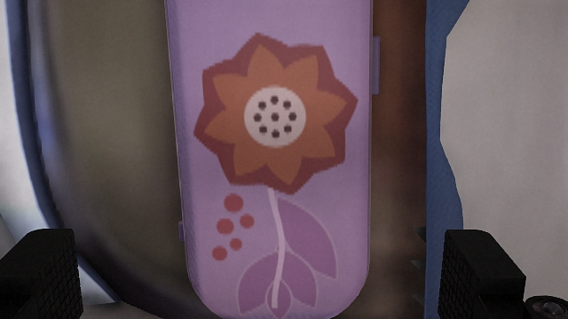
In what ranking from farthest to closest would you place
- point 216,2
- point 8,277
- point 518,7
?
1. point 216,2
2. point 518,7
3. point 8,277

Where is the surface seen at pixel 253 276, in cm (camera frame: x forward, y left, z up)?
(23.9, 1.3, -5.0)

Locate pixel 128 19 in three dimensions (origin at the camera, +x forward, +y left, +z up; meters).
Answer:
(0.247, 0.068, 0.061)

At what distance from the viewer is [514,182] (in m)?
0.191

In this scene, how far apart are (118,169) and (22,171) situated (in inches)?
1.59

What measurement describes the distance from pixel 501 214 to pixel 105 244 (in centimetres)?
17.7

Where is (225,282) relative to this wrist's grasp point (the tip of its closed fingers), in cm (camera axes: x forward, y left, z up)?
(13.4, 2.0, -3.0)

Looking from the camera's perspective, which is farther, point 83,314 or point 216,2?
point 83,314

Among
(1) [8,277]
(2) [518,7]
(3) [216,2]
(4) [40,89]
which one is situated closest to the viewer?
(1) [8,277]

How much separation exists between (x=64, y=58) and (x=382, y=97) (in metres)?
0.142

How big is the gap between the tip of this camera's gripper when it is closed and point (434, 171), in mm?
109

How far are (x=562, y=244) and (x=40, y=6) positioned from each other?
0.223 metres

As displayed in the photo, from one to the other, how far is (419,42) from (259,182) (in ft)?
0.311

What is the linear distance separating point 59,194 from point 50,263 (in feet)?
0.591

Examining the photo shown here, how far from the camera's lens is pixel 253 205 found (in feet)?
0.755

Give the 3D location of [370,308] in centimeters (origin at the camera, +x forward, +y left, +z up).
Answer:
(28.0, -4.3, -7.4)

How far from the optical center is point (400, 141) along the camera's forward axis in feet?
0.857

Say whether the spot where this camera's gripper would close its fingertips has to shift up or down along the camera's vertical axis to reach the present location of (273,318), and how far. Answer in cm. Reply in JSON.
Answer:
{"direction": "down", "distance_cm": 4.7}

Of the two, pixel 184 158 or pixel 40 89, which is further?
pixel 40 89

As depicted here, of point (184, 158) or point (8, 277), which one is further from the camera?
point (184, 158)

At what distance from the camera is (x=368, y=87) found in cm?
21.9

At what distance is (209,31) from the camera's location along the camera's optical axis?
21.2 cm

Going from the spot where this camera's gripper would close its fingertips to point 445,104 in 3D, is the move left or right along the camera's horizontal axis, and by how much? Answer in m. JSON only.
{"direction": "right", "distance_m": 0.060}

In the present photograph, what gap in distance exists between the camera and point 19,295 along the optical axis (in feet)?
0.289

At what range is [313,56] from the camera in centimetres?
21.4

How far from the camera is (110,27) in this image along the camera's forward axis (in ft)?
0.810

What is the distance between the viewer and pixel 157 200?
0.874 feet
